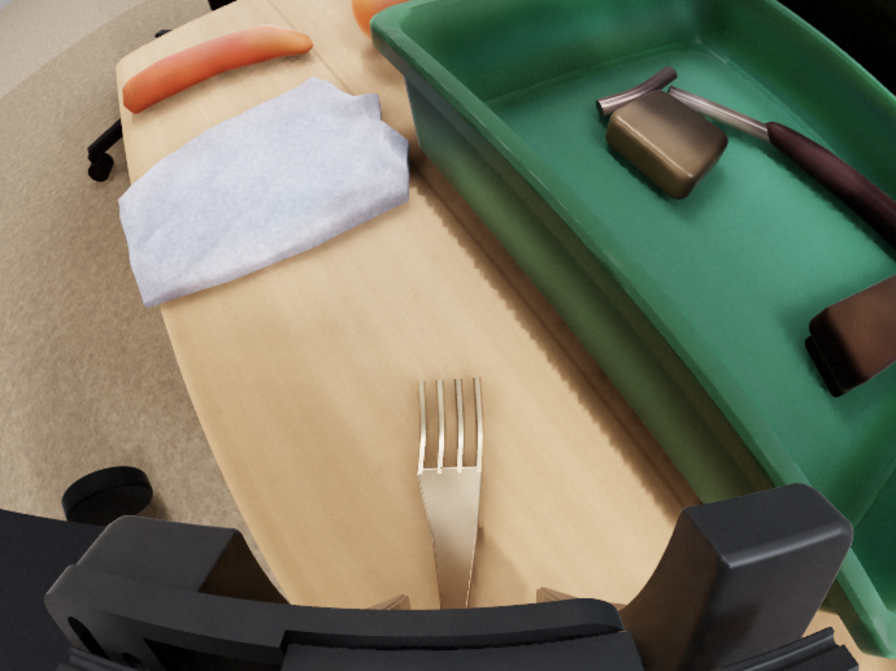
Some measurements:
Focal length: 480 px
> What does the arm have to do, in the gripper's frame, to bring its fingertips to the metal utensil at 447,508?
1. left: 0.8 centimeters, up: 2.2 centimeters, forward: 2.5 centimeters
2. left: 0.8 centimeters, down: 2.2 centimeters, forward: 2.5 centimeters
1
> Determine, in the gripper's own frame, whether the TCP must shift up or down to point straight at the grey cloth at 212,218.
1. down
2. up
2
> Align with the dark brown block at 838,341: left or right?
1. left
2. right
2
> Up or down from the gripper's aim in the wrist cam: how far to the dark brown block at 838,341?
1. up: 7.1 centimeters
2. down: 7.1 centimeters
1
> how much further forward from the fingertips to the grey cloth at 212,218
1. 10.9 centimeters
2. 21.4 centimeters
1
